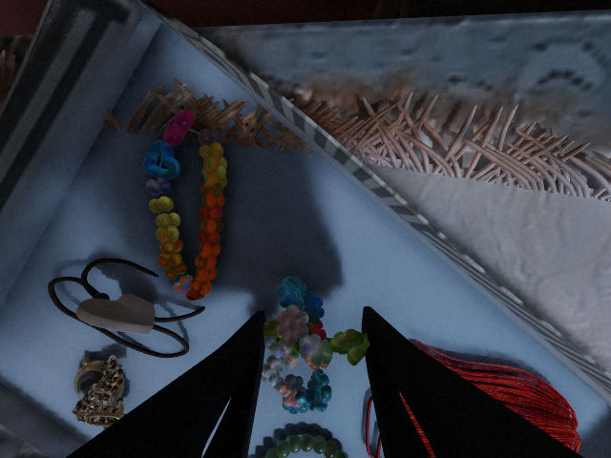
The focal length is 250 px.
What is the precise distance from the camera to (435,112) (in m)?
0.12

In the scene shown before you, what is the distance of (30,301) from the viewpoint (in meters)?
0.14

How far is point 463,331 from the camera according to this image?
0.13 m

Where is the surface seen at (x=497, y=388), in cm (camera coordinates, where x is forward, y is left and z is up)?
(12.1, -9.4, -7.8)

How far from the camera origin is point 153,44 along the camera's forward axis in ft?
0.39

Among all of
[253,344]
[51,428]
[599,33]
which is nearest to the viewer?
[253,344]

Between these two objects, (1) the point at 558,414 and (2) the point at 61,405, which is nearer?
(1) the point at 558,414

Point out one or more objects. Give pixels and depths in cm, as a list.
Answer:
- gold wristwatch [102, 375]: 13.6 cm
- red knot tassel charm [558, 430]: 12.0 cm
- rainbow bead bracelet [207, 152]: 11.4 cm
- green bead bracelet [328, 452]: 13.5 cm
- colourful flower bead bracelet [320, 350]: 9.1 cm

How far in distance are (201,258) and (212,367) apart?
0.07 meters

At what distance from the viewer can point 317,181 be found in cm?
12.3

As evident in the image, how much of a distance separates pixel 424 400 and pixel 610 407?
0.552 ft

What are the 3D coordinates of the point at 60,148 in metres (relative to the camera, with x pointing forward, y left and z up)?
(0.111, 0.110, 0.036)

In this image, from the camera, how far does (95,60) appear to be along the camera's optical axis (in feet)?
0.33

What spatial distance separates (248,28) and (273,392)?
0.19m

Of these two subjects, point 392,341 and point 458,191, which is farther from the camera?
point 458,191

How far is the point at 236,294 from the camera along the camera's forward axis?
5.27 inches

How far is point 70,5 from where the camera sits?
0.09m
